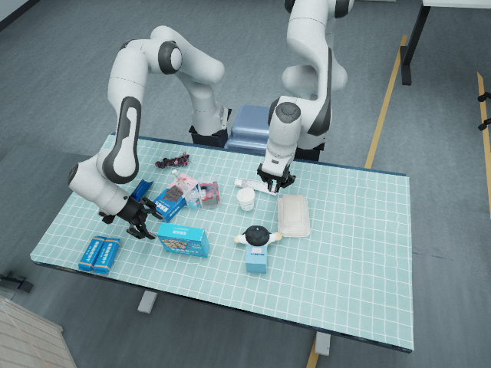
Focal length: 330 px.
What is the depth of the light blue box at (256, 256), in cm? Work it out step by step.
Actual size ≈ 9.8 cm
Opposite edges: (255, 272), (257, 246)
Size in the image = √((257 - 255)² + (272 - 246)²) = 26 px
Distance from the camera = focal length × actual size / size in the image = 330 × 9.8 / 26 = 124.4 cm
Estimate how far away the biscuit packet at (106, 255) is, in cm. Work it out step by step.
Actual size ≈ 13.5 cm
Opposite edges: (100, 272), (114, 238)
Size in the image = √((114 - 100)² + (272 - 238)²) = 37 px
Distance from the camera = focal length × actual size / size in the image = 330 × 13.5 / 37 = 120.4 cm
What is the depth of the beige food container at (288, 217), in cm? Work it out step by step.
Actual size ≈ 16.3 cm
Opposite edges: (294, 194), (294, 235)
Size in the image = 235 - 194 = 41 px
Distance from the camera = focal length × actual size / size in the image = 330 × 16.3 / 41 = 131.2 cm
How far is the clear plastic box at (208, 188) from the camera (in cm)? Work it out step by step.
Actual size ≈ 13.5 cm
Opposite edges: (206, 175), (211, 207)
Size in the image = √((211 - 206)² + (207 - 175)²) = 32 px
Distance from the camera = focal length × actual size / size in the image = 330 × 13.5 / 32 = 139.2 cm
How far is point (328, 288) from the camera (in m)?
1.16
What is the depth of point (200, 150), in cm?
159.8
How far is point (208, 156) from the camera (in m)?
1.57
